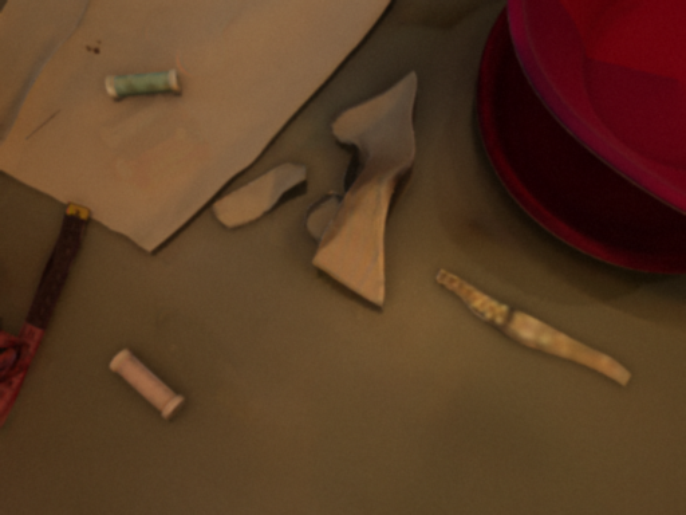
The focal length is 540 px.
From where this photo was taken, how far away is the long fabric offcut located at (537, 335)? ~404 millimetres
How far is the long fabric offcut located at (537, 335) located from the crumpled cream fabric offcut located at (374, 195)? ~162 millimetres
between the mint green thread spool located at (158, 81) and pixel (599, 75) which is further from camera The mint green thread spool located at (158, 81)
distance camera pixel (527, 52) ~273 millimetres
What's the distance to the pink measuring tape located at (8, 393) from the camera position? ~412 millimetres
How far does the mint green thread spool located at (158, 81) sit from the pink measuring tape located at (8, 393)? ~267 millimetres
